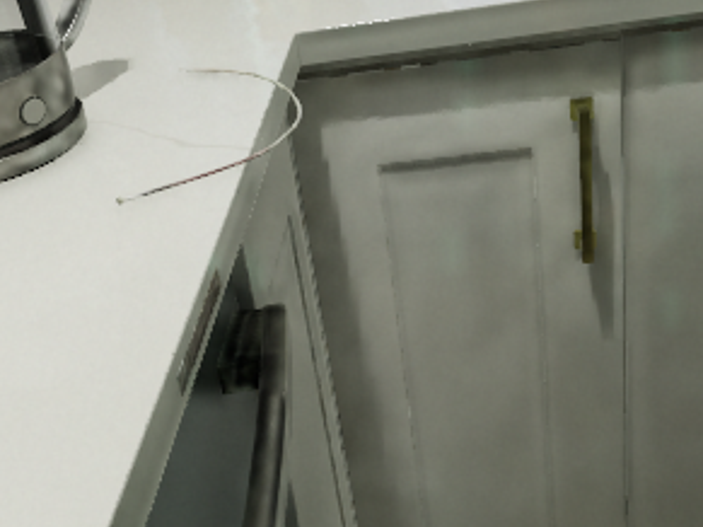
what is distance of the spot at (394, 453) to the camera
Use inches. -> about 46.6 inches
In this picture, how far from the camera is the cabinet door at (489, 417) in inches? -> about 45.6 inches
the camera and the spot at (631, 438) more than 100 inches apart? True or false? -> false
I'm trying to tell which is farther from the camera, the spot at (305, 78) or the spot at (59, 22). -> the spot at (305, 78)
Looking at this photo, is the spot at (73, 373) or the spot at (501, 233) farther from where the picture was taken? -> the spot at (501, 233)
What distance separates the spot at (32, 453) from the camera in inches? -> about 18.3 inches
